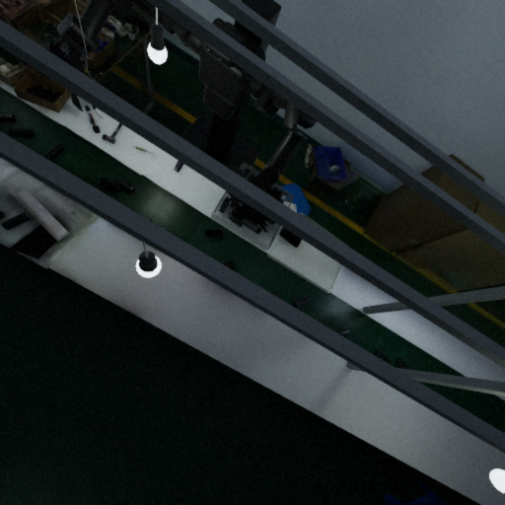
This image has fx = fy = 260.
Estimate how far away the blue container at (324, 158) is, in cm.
246.6
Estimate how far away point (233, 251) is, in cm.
144.8
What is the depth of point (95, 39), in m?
1.149
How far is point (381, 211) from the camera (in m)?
2.717
